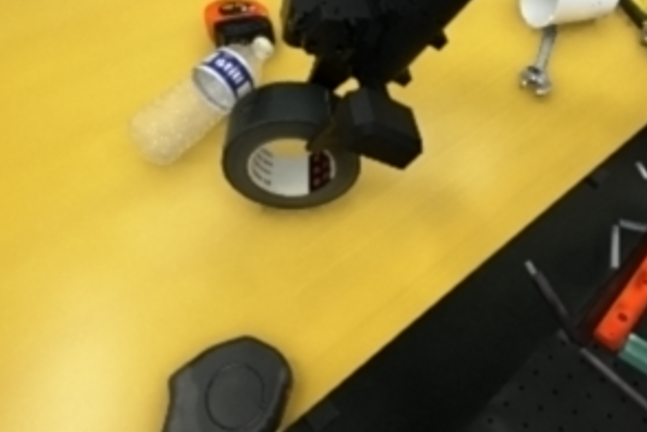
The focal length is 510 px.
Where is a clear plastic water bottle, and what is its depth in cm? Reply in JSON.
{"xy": [203, 100], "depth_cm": 53.5}
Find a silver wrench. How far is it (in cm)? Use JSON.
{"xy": [538, 76], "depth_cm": 64.0}
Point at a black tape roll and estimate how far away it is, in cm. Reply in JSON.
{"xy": [320, 179], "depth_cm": 49.1}
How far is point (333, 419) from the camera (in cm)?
104.6
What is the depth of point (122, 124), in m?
0.579
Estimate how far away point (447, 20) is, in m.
0.359
